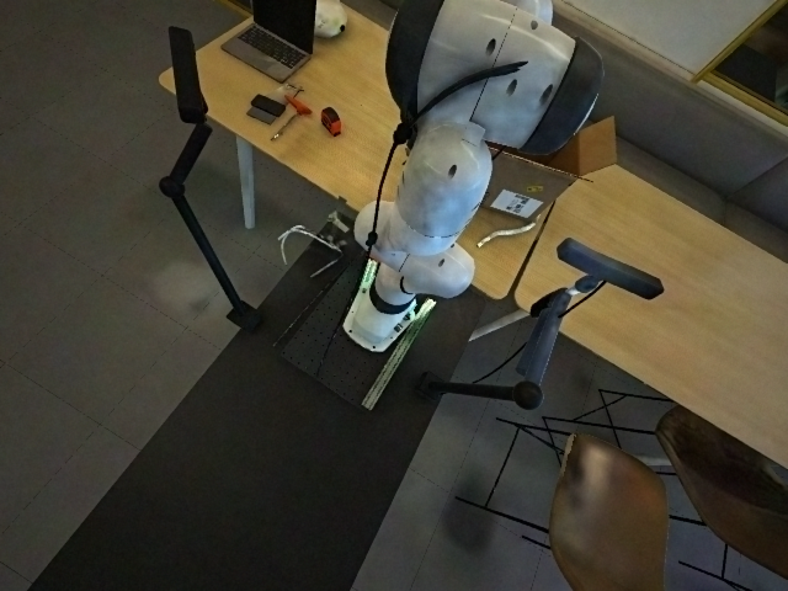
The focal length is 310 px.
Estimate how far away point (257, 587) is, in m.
0.693
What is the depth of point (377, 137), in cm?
122.2
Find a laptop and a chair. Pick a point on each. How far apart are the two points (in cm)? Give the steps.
Laptop: pixel (277, 60), depth ~ 124.9 cm
Chair: pixel (602, 494), depth ~ 115.1 cm
Offset in the image plane ~ 210.1 cm
Depth offset = 124.9 - 115.1 = 9.8 cm
Total distance = sqrt(offset in the image plane**2 + depth offset**2) = sqrt(210.1**2 + 9.8**2) = 210.3 cm
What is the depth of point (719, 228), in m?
1.382
